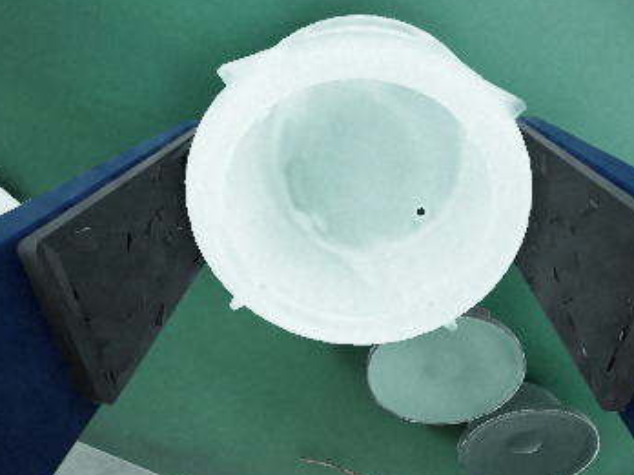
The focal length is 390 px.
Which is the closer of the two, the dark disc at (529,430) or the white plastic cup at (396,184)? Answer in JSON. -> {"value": "white plastic cup"}
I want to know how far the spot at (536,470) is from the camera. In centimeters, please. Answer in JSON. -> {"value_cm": 14.9}
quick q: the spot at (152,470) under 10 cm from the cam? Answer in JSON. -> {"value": false}
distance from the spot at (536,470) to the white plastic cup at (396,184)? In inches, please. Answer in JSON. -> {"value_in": 5.3}
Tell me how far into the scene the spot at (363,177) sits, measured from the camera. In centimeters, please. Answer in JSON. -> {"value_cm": 10.0}
